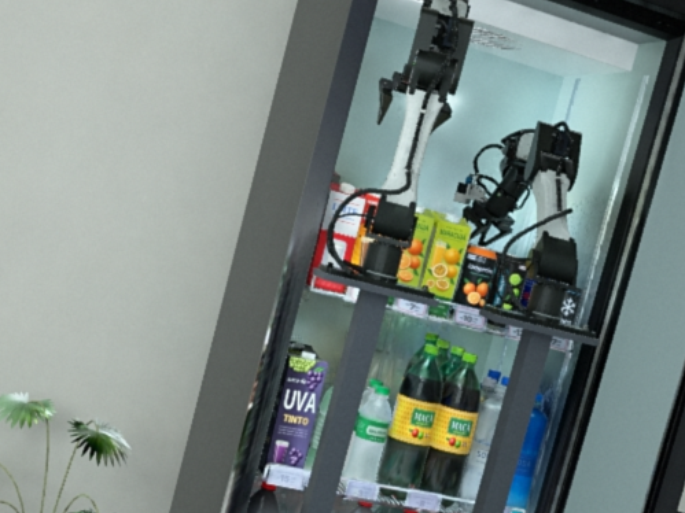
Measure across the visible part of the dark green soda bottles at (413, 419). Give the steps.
Real span ~ 27.9 cm
Edge pixels: (396, 486), (430, 354)
Span in the image = sqrt((430 - 396)**2 + (486 - 354)**2) = 136 px
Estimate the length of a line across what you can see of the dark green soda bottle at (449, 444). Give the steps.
Real span ~ 27.9 cm
Edge pixels: (438, 493), (469, 362)
Span in the image = sqrt((469 - 438)**2 + (493 - 362)**2) = 135 px
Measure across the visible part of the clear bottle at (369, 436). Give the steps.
Real span ~ 17.6 cm
Edge pixels: (359, 479), (380, 395)
Span in the image = sqrt((380 - 359)**2 + (479 - 395)**2) = 87 px
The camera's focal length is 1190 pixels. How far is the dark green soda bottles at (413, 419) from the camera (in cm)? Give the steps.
Distance from the camera = focal length * real span / span in the image = 1190 * 27.9 / 136 = 244.1 cm
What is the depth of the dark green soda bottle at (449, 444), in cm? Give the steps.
Distance from the camera = focal length * real span / span in the image = 1190 * 27.9 / 135 = 245.9 cm
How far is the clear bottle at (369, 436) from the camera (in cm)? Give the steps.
Distance from the camera = focal length * real span / span in the image = 1190 * 17.6 / 87 = 240.7 cm
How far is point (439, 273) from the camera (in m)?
2.396
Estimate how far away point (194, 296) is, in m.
2.841
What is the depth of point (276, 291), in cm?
226.0
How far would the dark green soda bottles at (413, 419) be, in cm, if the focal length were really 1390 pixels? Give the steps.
Distance from the camera = focal length * real span / span in the image = 1390 * 27.9 / 136 = 285.2 cm
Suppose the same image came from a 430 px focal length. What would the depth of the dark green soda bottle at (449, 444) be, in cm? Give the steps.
Distance from the camera = focal length * real span / span in the image = 430 * 27.9 / 135 = 88.9 cm
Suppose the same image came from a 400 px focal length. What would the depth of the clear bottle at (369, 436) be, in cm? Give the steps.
Distance from the camera = focal length * real span / span in the image = 400 * 17.6 / 87 = 80.9 cm
